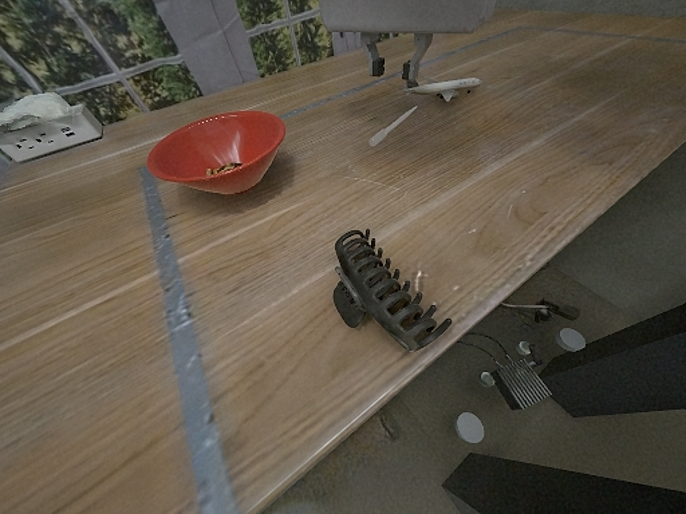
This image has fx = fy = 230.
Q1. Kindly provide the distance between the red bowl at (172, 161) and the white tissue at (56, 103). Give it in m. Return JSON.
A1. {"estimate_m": 0.345}

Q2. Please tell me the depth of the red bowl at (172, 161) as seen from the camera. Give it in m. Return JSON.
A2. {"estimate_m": 0.292}

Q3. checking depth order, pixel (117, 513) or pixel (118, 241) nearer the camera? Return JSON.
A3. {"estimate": "pixel (117, 513)"}

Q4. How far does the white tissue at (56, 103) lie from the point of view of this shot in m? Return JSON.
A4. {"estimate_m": 0.409}

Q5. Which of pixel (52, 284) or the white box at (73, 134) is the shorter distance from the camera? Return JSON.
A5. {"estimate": "pixel (52, 284)"}

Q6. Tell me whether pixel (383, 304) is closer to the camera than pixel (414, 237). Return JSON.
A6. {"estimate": true}

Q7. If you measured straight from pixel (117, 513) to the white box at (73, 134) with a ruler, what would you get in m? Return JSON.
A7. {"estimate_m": 0.615}

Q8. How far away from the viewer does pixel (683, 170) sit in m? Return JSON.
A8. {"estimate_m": 0.705}

